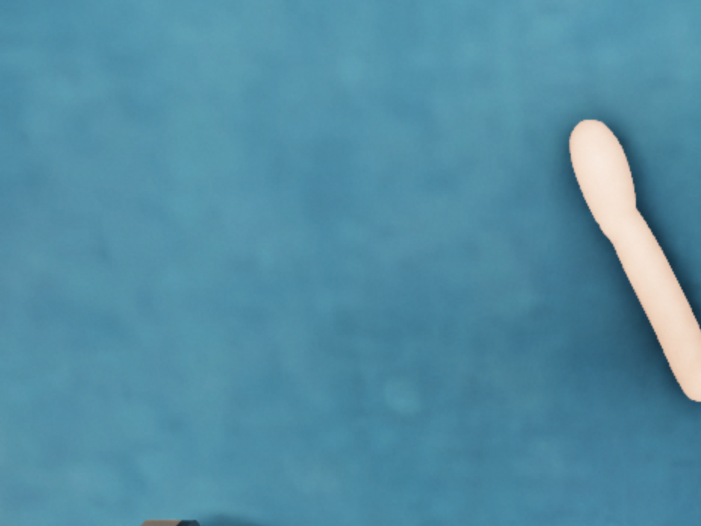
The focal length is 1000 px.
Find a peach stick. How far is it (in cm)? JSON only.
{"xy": [607, 158], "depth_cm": 33.9}
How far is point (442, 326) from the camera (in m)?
0.373
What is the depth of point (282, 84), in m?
0.352
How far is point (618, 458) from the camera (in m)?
0.385
